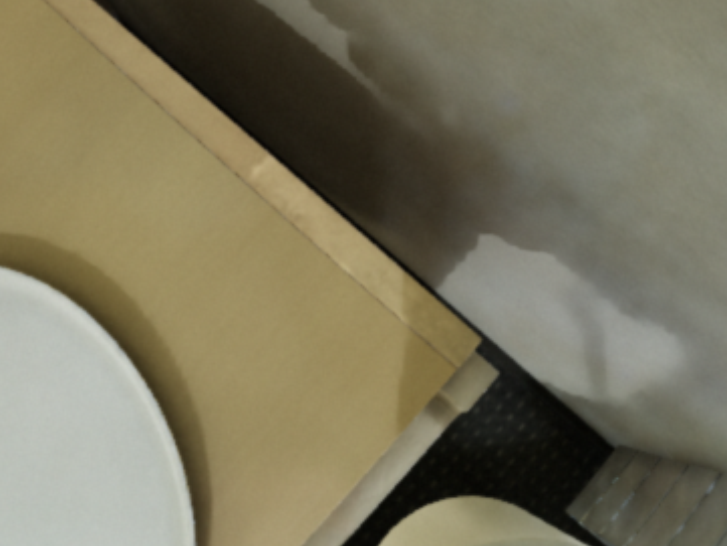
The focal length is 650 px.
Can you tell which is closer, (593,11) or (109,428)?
(593,11)

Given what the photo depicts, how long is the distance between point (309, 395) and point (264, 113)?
1.789 feet

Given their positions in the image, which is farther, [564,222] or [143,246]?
[564,222]

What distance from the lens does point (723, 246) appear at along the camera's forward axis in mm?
262

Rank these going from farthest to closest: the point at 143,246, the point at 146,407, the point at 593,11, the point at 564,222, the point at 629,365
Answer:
1. the point at 629,365
2. the point at 564,222
3. the point at 143,246
4. the point at 146,407
5. the point at 593,11

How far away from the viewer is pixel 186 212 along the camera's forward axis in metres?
0.323

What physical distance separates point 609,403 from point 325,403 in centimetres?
48.8

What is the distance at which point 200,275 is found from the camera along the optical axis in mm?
318

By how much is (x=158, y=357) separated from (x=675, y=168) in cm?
25.8

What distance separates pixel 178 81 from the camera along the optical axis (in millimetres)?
329

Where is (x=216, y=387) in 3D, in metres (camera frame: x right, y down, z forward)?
(-0.073, 0.056, 0.311)

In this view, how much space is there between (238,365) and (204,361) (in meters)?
0.018

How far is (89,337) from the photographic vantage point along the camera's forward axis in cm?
30.6

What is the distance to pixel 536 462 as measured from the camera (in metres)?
0.998

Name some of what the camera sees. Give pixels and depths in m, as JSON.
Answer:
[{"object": "white plate", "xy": [5, 508], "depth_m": 0.296}]

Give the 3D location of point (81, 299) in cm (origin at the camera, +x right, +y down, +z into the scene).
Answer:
(-14.8, 1.3, 31.7)

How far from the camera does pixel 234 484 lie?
304 millimetres

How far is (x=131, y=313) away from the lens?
1.036 ft
